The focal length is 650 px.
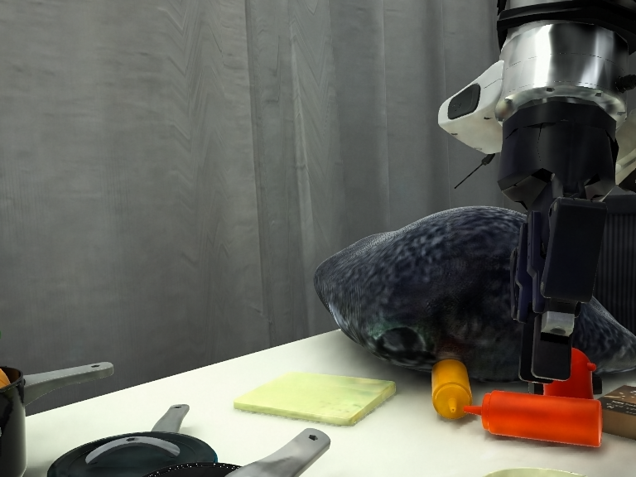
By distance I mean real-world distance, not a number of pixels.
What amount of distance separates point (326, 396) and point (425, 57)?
49.44 inches

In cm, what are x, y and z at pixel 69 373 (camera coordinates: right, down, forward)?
(-20.6, 11.2, 54.3)

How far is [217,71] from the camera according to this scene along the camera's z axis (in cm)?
115.2

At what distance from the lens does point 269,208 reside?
1255 millimetres

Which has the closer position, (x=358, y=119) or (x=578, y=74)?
(x=578, y=74)

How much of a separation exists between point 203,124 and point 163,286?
28.8cm

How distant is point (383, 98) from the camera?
154.5 cm

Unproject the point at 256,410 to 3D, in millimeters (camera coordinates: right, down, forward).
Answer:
(-61, 170, 647)

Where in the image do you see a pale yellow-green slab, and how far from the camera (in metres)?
[354, 394], 0.657 metres

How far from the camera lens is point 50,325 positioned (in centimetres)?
94.4

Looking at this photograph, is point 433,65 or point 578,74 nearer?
point 578,74

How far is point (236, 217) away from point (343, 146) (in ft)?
1.260

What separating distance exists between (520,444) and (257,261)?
75.5 centimetres

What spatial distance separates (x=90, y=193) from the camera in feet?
3.222

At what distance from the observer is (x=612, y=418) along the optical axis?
54.2 centimetres

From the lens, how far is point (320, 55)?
1372 mm

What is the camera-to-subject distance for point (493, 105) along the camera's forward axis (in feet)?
1.511

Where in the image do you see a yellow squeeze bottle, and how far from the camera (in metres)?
[452, 387], 0.591 metres

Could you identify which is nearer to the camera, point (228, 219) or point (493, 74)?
point (493, 74)
